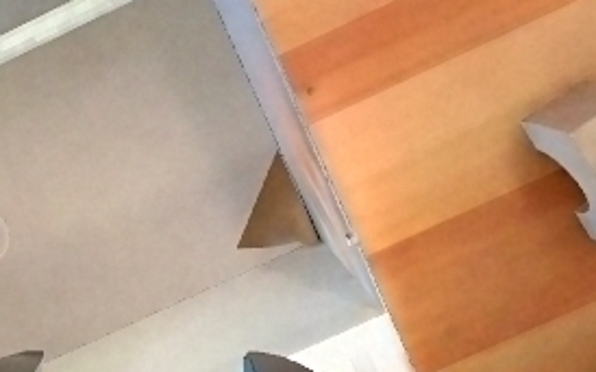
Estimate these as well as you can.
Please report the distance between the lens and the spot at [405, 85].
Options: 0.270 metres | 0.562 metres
0.270 metres
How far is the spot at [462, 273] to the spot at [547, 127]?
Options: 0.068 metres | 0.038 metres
0.068 metres
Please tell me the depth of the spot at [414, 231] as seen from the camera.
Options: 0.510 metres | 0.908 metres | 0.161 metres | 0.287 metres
0.287 metres
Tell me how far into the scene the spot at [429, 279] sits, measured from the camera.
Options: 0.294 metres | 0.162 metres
0.294 metres
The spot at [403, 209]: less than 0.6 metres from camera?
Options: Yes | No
Yes
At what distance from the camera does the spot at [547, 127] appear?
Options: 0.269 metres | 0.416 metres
0.269 metres
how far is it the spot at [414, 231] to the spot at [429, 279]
0.022 metres
